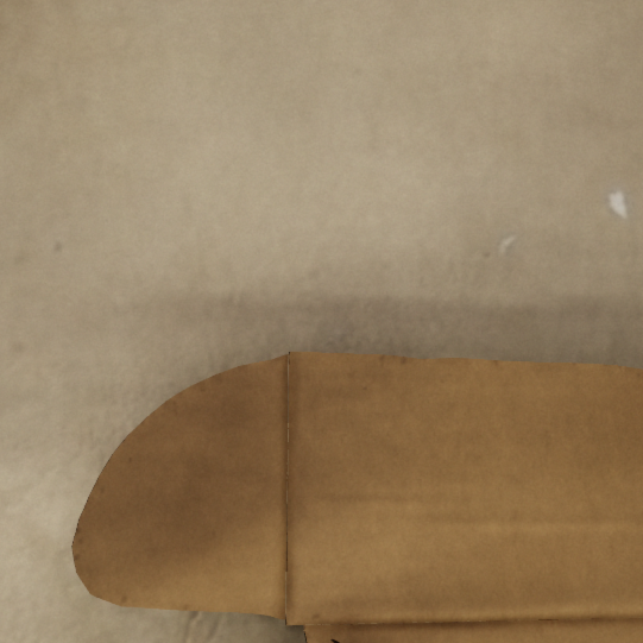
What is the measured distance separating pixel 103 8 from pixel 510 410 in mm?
142

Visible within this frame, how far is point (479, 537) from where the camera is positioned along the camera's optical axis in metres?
0.153

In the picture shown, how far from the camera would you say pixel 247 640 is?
185 millimetres

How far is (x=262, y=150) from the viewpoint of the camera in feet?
0.682

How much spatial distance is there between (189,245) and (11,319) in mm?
46

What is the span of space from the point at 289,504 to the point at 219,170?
94mm

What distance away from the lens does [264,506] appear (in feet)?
0.476

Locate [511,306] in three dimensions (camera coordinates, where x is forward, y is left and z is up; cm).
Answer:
(21.6, -5.1, 0.4)

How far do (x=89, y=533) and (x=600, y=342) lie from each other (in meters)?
0.148

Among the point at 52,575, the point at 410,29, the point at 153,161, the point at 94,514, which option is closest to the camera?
the point at 94,514

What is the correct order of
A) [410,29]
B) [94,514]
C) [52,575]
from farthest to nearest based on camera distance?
[410,29], [52,575], [94,514]

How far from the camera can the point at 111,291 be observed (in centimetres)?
19.2

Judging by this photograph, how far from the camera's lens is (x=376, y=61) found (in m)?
0.220

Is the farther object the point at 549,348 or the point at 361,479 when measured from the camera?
the point at 549,348

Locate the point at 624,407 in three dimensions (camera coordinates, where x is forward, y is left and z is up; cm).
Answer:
(16.6, -6.3, -1.8)

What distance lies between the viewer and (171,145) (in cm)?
20.3

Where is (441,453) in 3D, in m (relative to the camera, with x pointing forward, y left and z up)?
(0.156, -0.023, -0.026)

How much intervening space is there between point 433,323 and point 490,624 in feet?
0.270

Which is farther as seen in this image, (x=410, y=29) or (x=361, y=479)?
(x=410, y=29)

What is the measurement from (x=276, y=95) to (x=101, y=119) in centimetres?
4.5

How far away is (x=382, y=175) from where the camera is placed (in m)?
0.214

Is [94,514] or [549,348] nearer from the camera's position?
[94,514]

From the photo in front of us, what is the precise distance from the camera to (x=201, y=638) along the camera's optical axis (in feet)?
0.600
